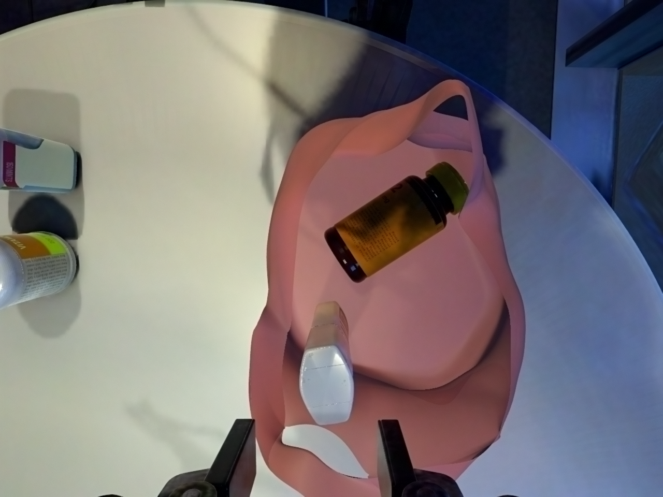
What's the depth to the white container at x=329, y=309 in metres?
Roughly 0.308 m.

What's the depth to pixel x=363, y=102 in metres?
Roughly 0.330 m.

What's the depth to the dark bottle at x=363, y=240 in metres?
Roughly 0.289 m.

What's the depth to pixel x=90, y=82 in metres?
Roughly 0.332 m.

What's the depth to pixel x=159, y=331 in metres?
Roughly 0.351 m.

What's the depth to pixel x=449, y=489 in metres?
Roughly 0.109 m.

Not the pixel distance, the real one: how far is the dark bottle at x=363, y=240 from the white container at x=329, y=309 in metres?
Roughly 0.061 m.

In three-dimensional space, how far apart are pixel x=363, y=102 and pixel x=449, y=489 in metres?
Roughly 0.288 m.

